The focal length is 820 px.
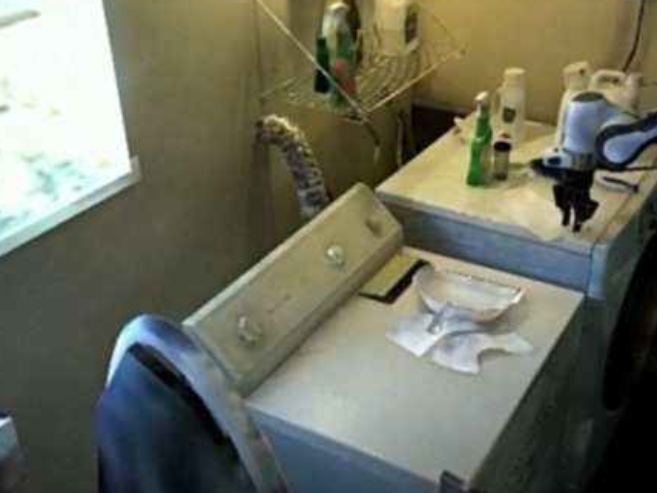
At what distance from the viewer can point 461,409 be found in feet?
5.62

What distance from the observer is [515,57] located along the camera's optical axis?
2823 mm

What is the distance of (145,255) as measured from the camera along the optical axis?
2.08 metres

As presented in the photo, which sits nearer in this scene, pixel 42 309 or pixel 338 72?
pixel 42 309

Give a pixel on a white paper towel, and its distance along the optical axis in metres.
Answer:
[513,205], 2.272 metres

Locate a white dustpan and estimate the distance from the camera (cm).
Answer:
[458, 298], 204.6 cm

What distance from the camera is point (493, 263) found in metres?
2.27

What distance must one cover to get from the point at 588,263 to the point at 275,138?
2.937ft

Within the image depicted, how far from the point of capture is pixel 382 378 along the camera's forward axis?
1.81 m

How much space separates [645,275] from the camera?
7.489 feet

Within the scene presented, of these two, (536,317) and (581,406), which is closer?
(536,317)

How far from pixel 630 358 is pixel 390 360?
2.913 ft

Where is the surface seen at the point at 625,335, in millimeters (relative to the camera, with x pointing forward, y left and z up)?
(2268, -809, -242)

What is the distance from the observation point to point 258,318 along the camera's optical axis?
184.2 centimetres

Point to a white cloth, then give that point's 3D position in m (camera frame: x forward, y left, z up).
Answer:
[467,354], at (1.852, -0.310, -0.240)

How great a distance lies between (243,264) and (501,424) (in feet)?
3.41

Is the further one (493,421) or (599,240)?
(599,240)

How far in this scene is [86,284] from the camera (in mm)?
1935

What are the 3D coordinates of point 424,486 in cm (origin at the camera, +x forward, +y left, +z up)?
(156.7, -18.1, -45.2)

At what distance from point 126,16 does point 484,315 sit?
3.494 feet
